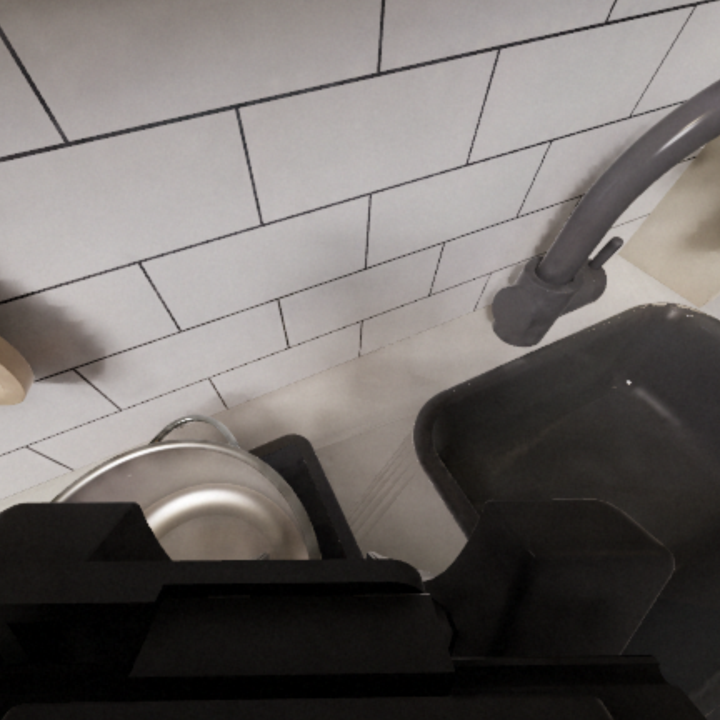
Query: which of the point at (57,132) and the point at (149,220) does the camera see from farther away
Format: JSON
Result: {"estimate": "point at (149,220)"}
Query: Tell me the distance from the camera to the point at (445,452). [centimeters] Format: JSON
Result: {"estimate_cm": 25}
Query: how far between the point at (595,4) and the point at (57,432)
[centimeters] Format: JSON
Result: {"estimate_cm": 29}
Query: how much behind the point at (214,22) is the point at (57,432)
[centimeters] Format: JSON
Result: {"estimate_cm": 5}
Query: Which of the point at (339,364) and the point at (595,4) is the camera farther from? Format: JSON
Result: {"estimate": "point at (339,364)"}
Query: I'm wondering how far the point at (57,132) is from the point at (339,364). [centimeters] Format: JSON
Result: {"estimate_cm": 17}
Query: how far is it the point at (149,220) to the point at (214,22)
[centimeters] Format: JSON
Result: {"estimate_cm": 6}
